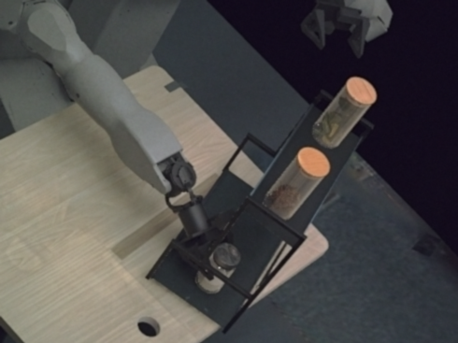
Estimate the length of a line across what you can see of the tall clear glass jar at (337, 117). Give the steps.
True size ≈ 6.4 cm
Endpoints: (326, 109), (350, 128)
Size in pixels = √((350 − 326)² + (128 − 109)²) = 31 px
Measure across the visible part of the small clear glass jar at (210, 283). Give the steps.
True size ≈ 5.8 cm
Endpoints: (195, 279), (221, 287)
Size in pixels = √((221 − 195)² + (287 − 279)²) = 27 px
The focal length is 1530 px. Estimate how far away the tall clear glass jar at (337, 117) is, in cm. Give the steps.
Depth = focal length × true size ÷ size in pixels = 1530 × 6.4 ÷ 31 = 315.9 cm
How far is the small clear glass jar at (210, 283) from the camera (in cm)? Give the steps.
Depth = focal length × true size ÷ size in pixels = 1530 × 5.8 ÷ 27 = 328.7 cm
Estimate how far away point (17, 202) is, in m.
3.155
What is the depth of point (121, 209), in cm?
326.9
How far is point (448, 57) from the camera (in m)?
4.349
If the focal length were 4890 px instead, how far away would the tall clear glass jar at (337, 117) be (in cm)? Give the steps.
Depth = focal length × true size ÷ size in pixels = 4890 × 6.4 ÷ 31 = 1009.5 cm
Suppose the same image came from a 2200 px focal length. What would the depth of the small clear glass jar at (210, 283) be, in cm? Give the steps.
Depth = focal length × true size ÷ size in pixels = 2200 × 5.8 ÷ 27 = 472.6 cm
